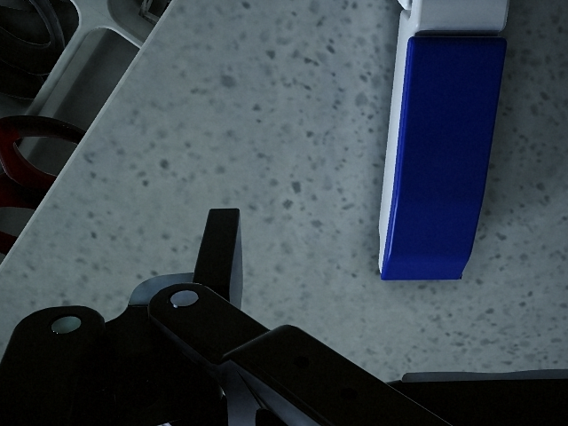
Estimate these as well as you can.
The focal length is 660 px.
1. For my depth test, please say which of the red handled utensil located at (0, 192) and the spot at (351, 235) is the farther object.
red handled utensil located at (0, 192)
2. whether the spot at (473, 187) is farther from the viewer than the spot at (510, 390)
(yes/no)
yes
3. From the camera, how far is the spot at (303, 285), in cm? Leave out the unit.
28.6
